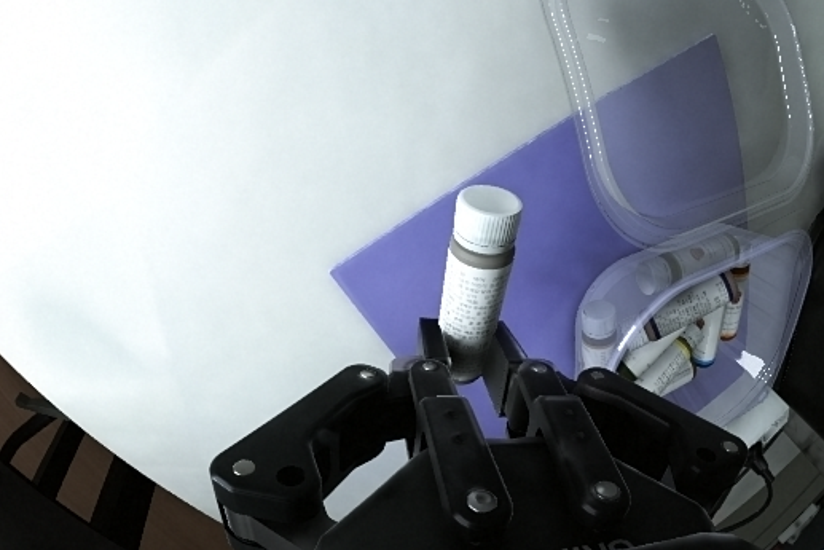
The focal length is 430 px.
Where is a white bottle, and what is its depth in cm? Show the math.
Location: (466, 324)
Edges: (441, 306), (498, 318)
Span in the image = sqrt((498 - 441)^2 + (318 - 306)^2) = 58 px
Actual span ≈ 2.1 cm
Depth = focal length * actual span / span in the image = 430 * 2.1 / 58 = 15.6 cm
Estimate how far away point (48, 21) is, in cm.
13.3
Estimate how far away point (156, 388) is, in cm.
22.9
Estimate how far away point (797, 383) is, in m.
0.290
